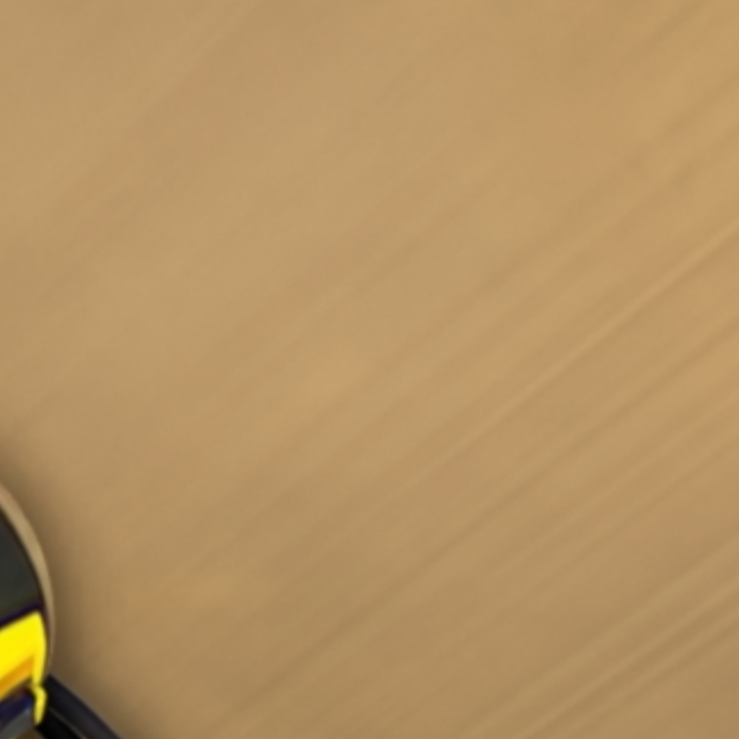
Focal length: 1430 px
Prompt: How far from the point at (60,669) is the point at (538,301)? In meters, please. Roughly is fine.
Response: Roughly 0.11 m.

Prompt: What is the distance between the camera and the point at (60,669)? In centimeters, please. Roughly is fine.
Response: Roughly 26 cm.

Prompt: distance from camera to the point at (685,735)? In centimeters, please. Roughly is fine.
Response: Roughly 22 cm.

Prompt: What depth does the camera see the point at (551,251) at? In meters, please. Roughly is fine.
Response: Roughly 0.22 m.

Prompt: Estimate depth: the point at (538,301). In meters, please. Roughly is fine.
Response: Roughly 0.22 m.

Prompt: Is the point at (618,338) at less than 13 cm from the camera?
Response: No.

